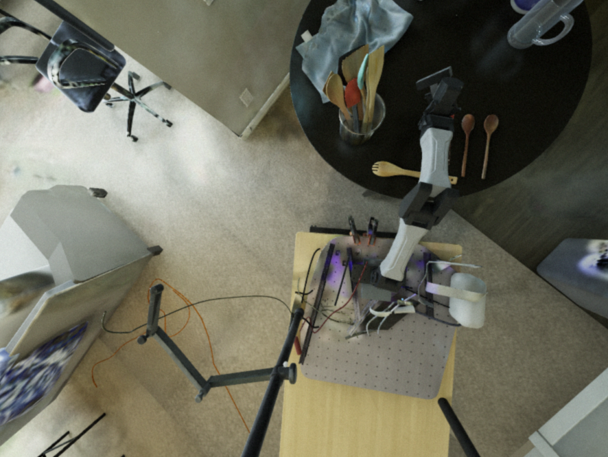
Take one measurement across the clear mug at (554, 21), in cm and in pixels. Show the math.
Real size ≈ 13.1 cm
Edge pixels: (536, 3), (566, 34)
Size in pixels = √((566 - 536)² + (34 - 3)²) = 43 px
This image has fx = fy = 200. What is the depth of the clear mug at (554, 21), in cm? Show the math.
Depth = focal length × real size / size in pixels = 200 × 13.1 / 43 = 60.9 cm
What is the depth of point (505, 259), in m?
1.41
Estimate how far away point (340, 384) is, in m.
0.85
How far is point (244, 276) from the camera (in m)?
1.68
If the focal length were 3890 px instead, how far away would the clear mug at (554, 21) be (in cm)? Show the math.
Depth = focal length × real size / size in pixels = 3890 × 13.1 / 43 = 1185.1 cm
